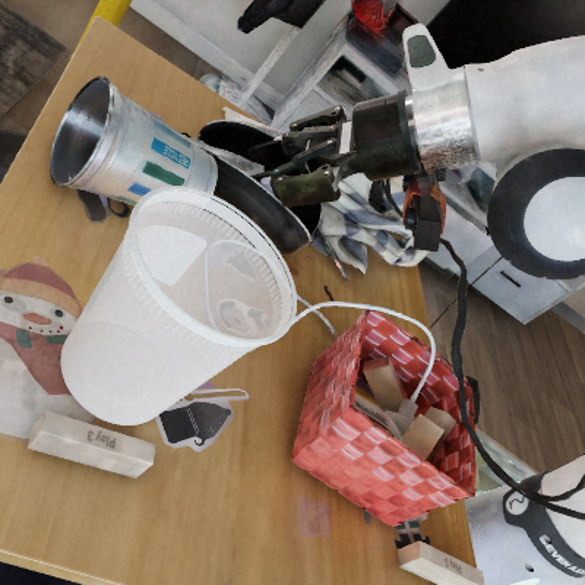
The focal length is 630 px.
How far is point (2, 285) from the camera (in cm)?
44.5
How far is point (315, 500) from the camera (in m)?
0.503
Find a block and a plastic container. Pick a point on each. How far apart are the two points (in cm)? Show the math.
Block: pixel (139, 458), depth ≈ 40.2 cm
Plastic container: pixel (186, 280), depth ≈ 45.7 cm
Offset across the image ≈ 11.7 cm
Depth offset = 45.7 − 40.2 = 5.5 cm
Total distance = √(offset across the image² + depth offset²) = √(11.7² + 5.5²) = 12.9 cm
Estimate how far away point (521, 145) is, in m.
0.543
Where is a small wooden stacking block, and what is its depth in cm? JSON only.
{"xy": [435, 571], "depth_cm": 51.3}
